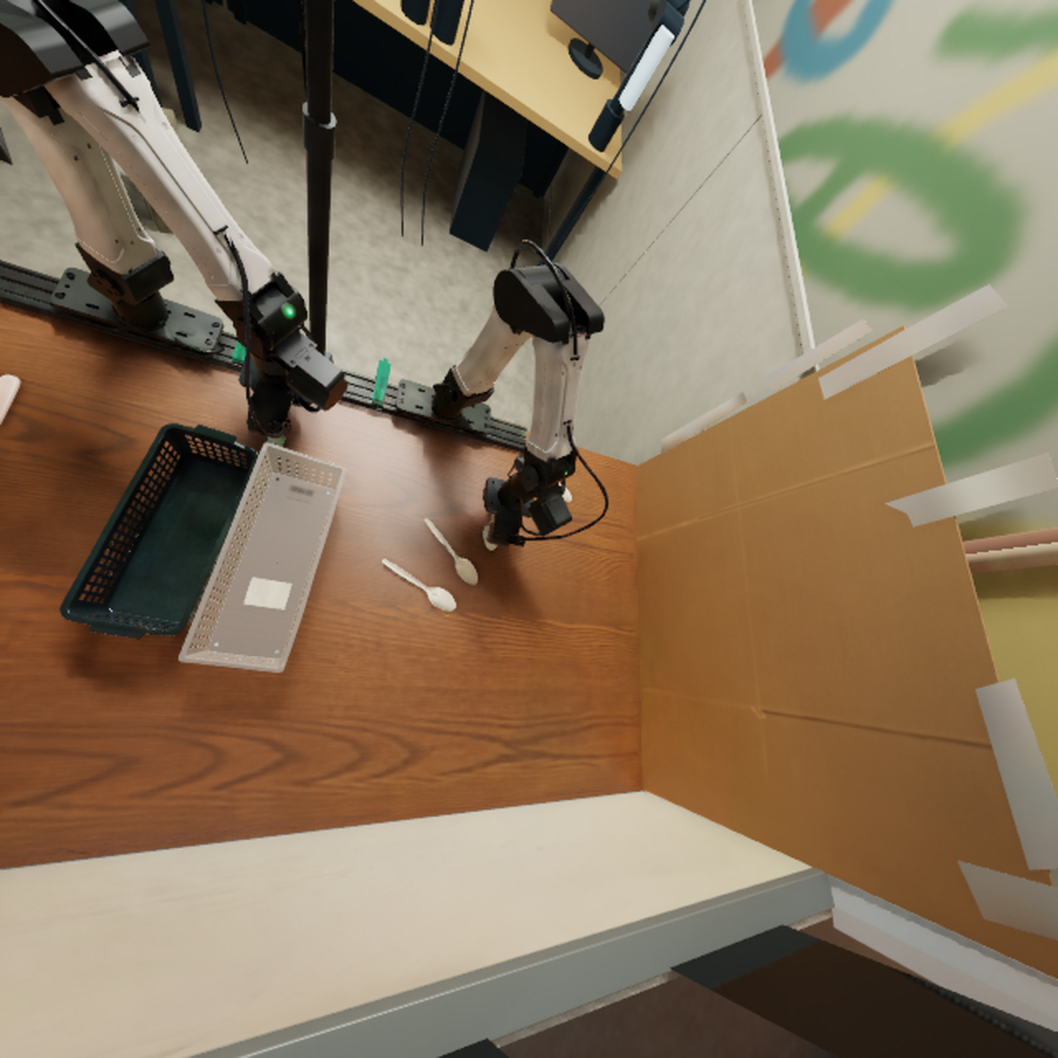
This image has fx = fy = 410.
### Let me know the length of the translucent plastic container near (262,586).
33.9 centimetres.

